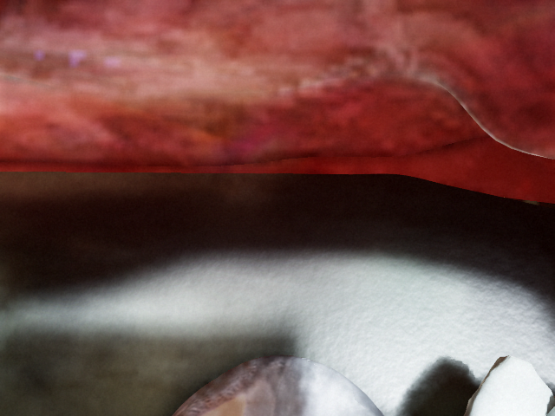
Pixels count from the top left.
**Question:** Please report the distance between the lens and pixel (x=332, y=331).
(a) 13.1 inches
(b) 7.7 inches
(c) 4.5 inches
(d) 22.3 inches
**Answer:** (b) 7.7 inches

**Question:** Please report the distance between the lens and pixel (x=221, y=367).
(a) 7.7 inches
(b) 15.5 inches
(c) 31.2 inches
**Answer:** (a) 7.7 inches

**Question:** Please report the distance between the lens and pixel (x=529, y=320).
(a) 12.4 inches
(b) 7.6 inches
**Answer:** (b) 7.6 inches

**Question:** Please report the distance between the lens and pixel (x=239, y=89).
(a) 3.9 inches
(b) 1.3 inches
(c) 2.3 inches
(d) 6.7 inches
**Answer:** (d) 6.7 inches

